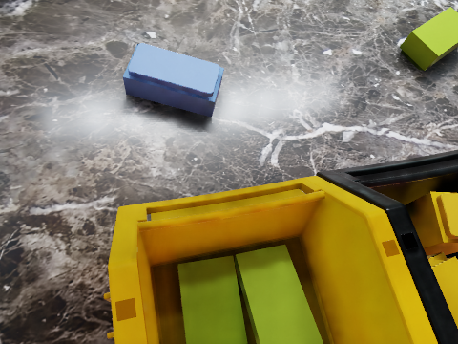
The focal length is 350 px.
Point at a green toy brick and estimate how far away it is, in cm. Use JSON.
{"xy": [263, 268], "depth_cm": 19.7}
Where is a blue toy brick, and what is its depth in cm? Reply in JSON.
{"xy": [150, 76], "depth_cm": 23.0}
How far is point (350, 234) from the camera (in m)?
0.169
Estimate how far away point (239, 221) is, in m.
0.188
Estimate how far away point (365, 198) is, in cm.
17.2
